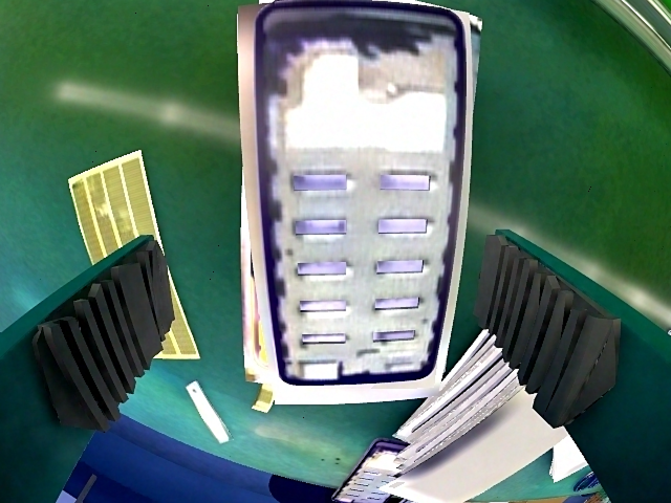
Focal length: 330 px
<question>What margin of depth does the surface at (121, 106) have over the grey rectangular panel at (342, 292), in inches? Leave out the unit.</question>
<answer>3.4</answer>
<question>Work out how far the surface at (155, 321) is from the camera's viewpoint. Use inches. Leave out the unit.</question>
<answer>2.7</answer>
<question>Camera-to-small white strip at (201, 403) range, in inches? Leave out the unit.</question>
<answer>12.4</answer>
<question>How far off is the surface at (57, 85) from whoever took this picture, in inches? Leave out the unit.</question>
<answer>8.3</answer>
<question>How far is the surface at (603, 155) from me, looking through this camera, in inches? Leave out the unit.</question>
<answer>8.3</answer>
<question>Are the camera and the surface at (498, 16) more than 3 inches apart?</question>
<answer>Yes.</answer>
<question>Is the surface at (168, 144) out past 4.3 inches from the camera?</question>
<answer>Yes.</answer>
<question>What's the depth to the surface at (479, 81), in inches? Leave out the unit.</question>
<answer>8.0</answer>
